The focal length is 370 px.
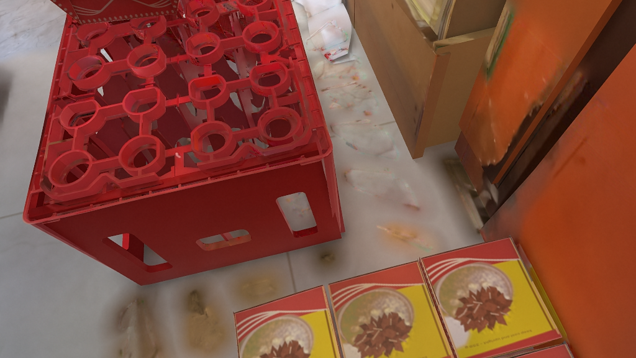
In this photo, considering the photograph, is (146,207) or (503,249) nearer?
(146,207)

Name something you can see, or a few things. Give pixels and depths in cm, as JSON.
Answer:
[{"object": "red crate", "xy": [228, 182], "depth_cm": 35.7}, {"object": "white folded paper", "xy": [331, 29], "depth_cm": 72.6}]

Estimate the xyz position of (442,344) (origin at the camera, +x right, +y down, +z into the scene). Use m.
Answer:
(0.124, 0.164, 0.371)

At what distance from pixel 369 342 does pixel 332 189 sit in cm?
16.0

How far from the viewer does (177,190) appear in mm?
341

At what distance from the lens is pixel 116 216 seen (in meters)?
0.365

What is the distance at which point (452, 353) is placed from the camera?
366mm

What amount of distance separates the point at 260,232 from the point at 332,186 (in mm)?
115

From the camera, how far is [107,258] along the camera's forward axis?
0.427 metres

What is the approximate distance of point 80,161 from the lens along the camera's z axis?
0.369 meters

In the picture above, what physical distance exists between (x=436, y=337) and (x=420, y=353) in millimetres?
24

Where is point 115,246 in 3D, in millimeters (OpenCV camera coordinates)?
(-228, 76, 421)

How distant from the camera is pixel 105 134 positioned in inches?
18.36

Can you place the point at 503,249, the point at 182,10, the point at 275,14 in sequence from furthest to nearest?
the point at 182,10
the point at 275,14
the point at 503,249

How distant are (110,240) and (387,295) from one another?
309 mm

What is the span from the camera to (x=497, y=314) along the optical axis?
37.9 centimetres

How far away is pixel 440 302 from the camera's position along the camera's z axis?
15.33 inches

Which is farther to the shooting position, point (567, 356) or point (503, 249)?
point (503, 249)
